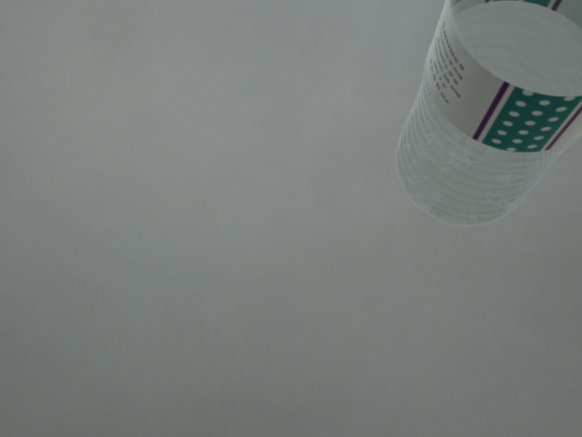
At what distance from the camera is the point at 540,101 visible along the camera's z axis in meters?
0.208

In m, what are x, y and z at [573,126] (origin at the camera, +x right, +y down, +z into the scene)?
(0.091, -0.030, 0.226)

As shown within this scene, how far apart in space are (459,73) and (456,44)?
0.035 feet

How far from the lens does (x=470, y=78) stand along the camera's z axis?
0.711 ft

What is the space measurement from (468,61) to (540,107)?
0.025 metres

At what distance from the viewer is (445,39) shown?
0.221 m

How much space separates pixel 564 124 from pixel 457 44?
43 millimetres

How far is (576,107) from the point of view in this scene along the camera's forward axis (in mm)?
211

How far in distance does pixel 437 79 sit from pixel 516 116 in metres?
0.033

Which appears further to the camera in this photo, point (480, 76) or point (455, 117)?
point (455, 117)

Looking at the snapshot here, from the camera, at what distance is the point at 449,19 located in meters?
0.215

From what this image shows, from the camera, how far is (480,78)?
212 millimetres

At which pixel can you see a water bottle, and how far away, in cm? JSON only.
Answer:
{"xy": [541, 61], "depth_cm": 19.0}

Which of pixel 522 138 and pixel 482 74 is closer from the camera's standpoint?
pixel 482 74

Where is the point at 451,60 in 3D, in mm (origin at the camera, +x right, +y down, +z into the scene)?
(51, -51, 222)

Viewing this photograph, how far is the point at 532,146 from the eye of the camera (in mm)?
237

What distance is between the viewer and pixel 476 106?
226 mm
